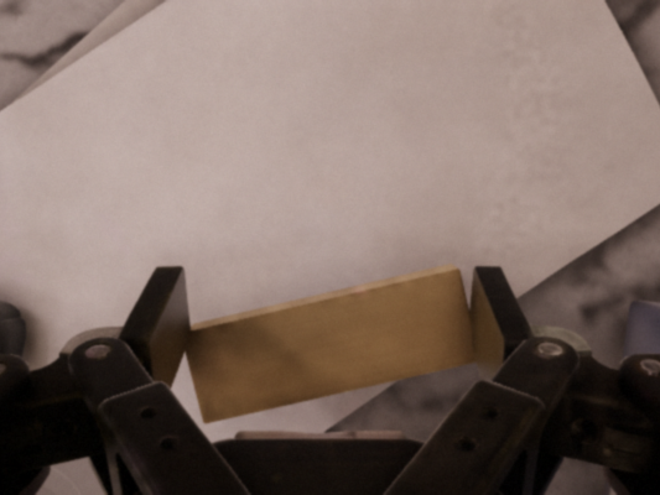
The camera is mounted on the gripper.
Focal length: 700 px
the point at (640, 15) depth estimate (centimeters): 23.1
camera range to the point at (588, 399) (centimeters): 13.4
d(the wooden block @ (380, 327), the point at (62, 266)) (centimeters): 12.3
the point at (336, 92) or the wooden block @ (380, 327) farther away: point at (336, 92)
lens-to-point at (62, 266) distance (centimeters): 24.4
range to the point at (456, 431) (centimeters): 11.0
farther one between the point at (409, 452) and the point at (255, 371): point at (255, 371)
